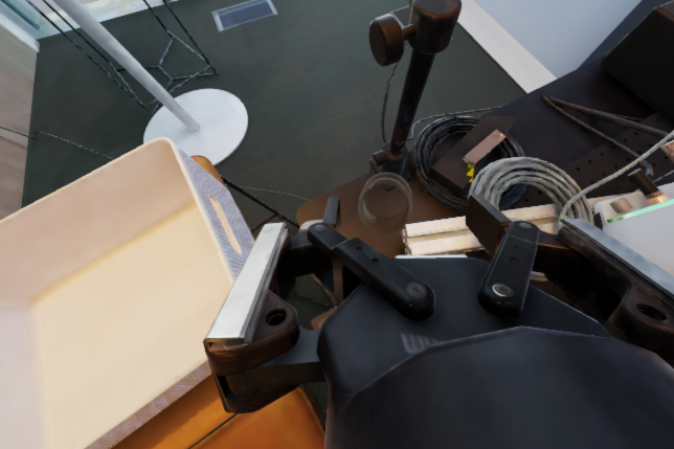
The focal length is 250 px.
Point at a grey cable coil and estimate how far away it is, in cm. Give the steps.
Location: (490, 176)
Edge pixels: (472, 181), (578, 187)
Size in the image = sqrt((578 - 472)^2 + (187 - 181)^2) = 106 px
Actual size ≈ 12.0 cm
Depth = focal length * actual size / size in the image = 250 * 12.0 / 106 = 28.3 cm
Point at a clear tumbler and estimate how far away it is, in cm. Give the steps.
Location: (379, 204)
Edge pixels: (358, 203), (412, 203)
Size in the image = 412 - 358 = 54 px
Actual size ≈ 6.7 cm
Depth = focal length * actual size / size in the image = 250 * 6.7 / 54 = 31.0 cm
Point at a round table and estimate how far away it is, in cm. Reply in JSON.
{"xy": [208, 135], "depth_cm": 139.7}
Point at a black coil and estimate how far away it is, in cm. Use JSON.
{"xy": [463, 125], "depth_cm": 39.6}
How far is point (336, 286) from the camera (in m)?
0.103
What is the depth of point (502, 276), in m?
0.078
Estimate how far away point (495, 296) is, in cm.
7.1
